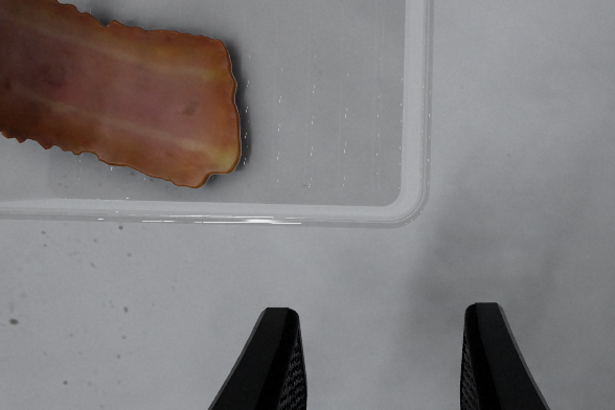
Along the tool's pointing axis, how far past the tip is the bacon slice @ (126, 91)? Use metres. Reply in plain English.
The approach-axis offset between the TCP and the bacon slice @ (126, 91) is 0.118 metres.
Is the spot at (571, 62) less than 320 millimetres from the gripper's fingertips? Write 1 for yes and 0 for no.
1
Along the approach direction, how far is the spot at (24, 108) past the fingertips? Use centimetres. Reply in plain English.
Along where the gripper points, the separation between its tips and the spot at (24, 108) is 10.0 centimetres.
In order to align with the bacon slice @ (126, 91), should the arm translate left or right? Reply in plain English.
In the photo, the bacon slice @ (126, 91) is found to the left of the gripper.
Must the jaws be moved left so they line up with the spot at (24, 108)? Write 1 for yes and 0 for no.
1
